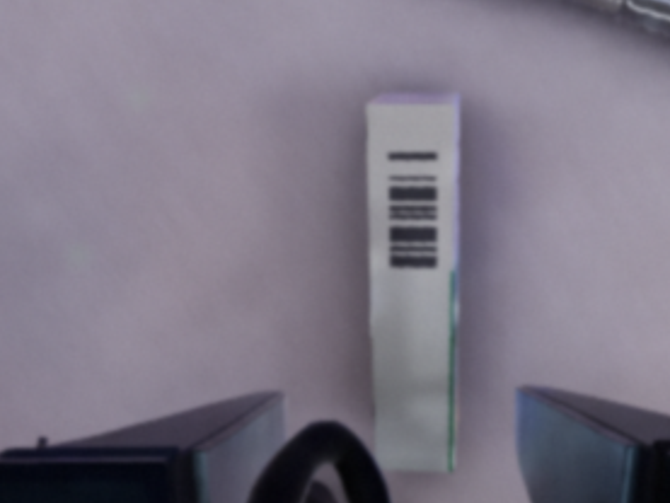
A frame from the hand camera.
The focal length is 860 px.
The spot at pixel (373, 105) sits 19.1 centimeters from the camera.
A string stretched from the spot at pixel (373, 105) to the spot at pixel (569, 194) would measure 5.9 centimeters.
The z-distance from the camera to the spot at pixel (569, 194) is 21.6 centimeters.
The depth of the spot at pixel (535, 407) is 16.1 centimeters.
